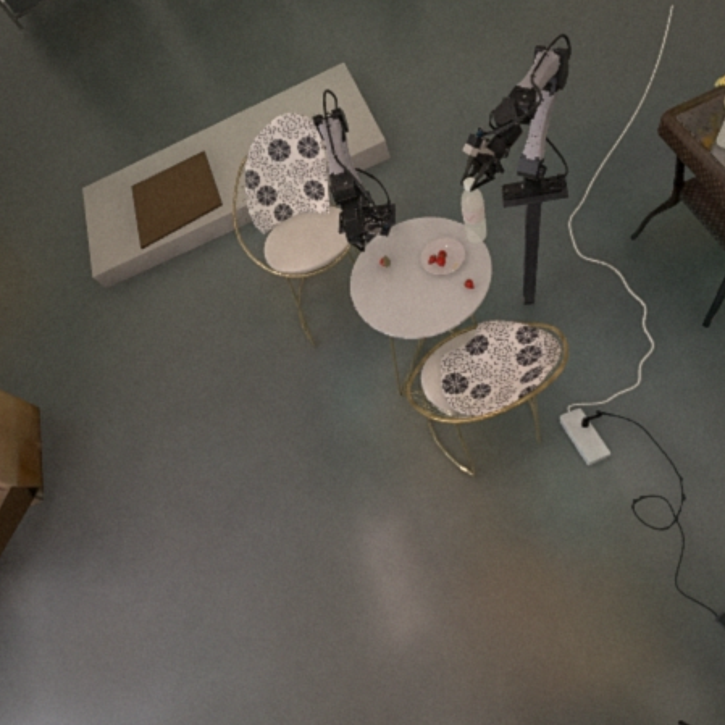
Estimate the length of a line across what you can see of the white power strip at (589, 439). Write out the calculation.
True size ~ 23.7 cm
Edges: (576, 408), (599, 460)
Apparent size = sqrt((599 - 576)**2 + (460 - 408)**2) = 57 px
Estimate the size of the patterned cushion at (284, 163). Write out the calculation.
True size ~ 41.1 cm
Edges: (279, 116), (290, 217)
Apparent size = sqrt((290 - 279)**2 + (217 - 116)**2) = 102 px
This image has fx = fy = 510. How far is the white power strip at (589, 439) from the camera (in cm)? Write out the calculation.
Depth = focal length * true size / apparent size = 510 * 23.7 / 57 = 212.1 cm
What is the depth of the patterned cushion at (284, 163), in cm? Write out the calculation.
Depth = focal length * true size / apparent size = 510 * 41.1 / 102 = 205.5 cm
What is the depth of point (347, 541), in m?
2.22
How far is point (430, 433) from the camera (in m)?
2.32
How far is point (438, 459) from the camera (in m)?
2.27
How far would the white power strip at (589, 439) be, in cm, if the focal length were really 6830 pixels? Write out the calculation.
Depth = focal length * true size / apparent size = 6830 * 23.7 / 57 = 2839.8 cm
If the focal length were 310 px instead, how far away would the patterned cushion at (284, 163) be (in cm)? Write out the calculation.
Depth = focal length * true size / apparent size = 310 * 41.1 / 102 = 124.9 cm
